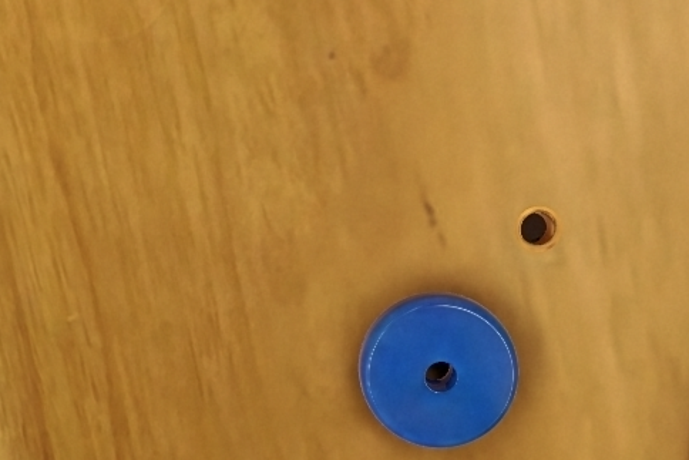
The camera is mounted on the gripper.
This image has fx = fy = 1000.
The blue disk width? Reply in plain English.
About 3.8 cm across.
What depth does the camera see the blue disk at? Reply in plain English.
That's 23.8 cm.
